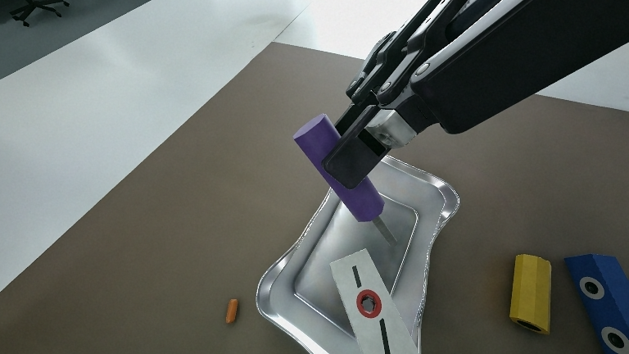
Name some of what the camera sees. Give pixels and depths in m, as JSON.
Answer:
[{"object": "punch", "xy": [315, 142], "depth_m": 0.097}, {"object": "yellow octagonal tube", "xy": [528, 273], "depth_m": 0.217}]

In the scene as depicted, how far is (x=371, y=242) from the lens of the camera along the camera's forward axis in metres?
0.26

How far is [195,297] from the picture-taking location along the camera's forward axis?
9.65 inches

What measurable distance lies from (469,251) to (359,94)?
10.18 inches

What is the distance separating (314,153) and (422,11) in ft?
0.29

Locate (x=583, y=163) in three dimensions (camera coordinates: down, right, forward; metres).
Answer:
(-0.020, 0.404, 0.304)

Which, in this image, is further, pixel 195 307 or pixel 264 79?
pixel 264 79

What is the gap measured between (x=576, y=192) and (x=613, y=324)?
0.549ft

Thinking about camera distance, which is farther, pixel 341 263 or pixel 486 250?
pixel 486 250

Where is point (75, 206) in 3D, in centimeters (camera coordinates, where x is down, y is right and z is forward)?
(4.6, -37.6, 31.9)

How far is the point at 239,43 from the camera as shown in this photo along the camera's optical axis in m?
0.55

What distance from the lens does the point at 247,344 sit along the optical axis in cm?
21.9

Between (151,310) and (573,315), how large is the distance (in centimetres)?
46.8

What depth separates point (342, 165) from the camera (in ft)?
0.32

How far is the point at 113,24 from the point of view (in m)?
0.66

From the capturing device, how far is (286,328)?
0.600 ft

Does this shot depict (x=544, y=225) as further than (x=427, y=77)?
Yes

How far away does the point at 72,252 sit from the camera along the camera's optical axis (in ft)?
0.92
